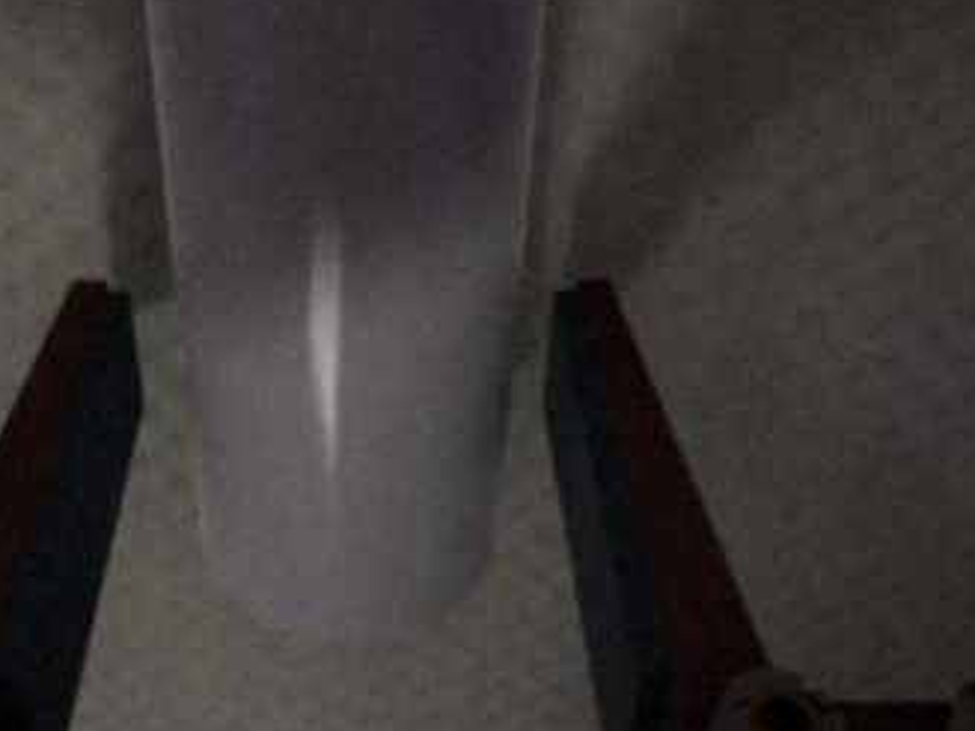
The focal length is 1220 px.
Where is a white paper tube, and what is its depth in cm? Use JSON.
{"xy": [393, 63], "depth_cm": 10.9}
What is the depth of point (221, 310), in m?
0.129
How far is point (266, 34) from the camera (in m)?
0.108
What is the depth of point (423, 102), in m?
0.112
